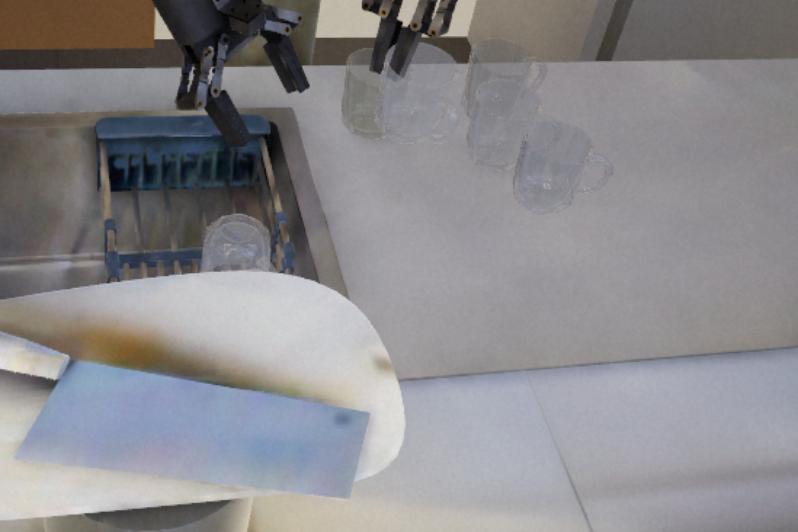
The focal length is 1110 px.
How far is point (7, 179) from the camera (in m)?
1.260
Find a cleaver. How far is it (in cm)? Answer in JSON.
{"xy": [275, 445], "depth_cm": 64.1}
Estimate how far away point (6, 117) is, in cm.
122.7
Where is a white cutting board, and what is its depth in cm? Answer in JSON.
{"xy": [223, 316], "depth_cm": 71.1}
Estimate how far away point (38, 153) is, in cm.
124.5
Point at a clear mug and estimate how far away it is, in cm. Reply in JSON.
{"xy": [412, 106], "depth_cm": 110.5}
